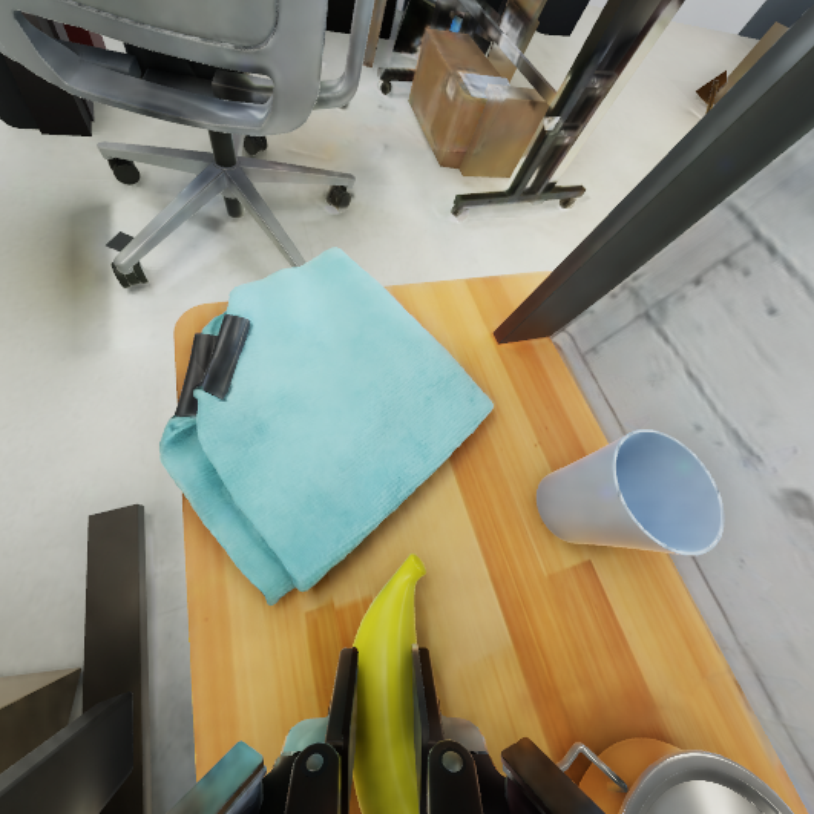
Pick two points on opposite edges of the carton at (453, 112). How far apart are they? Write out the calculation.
Real size ≈ 46.1 cm
Opposite edges: (441, 166), (471, 38)
Size in the image = √((471 - 441)² + (166 - 38)²) = 131 px
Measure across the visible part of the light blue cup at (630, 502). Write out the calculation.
Real size ≈ 5.0 cm
Opposite edges: (626, 546), (638, 429)
Size in the image = √((638 - 626)² + (546 - 429)²) = 118 px
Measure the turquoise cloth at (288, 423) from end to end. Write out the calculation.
Real size ≈ 15.6 cm
Opposite edges: (196, 512), (406, 311)
Size in the image = √((406 - 196)² + (512 - 311)²) = 291 px
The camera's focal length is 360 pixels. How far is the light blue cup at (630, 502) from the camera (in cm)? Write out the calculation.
Depth = focal length · real size / size in the image = 360 · 5.0 / 118 = 15.3 cm
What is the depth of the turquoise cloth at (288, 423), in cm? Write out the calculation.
Depth = focal length · real size / size in the image = 360 · 15.6 / 291 = 19.3 cm
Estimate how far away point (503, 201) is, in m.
1.176
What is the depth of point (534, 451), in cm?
21.5
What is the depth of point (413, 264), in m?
1.058
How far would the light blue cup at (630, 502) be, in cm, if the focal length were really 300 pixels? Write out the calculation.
Depth = focal length · real size / size in the image = 300 · 5.0 / 118 = 12.7 cm
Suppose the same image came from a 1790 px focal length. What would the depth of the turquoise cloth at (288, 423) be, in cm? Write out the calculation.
Depth = focal length · real size / size in the image = 1790 · 15.6 / 291 = 96.0 cm
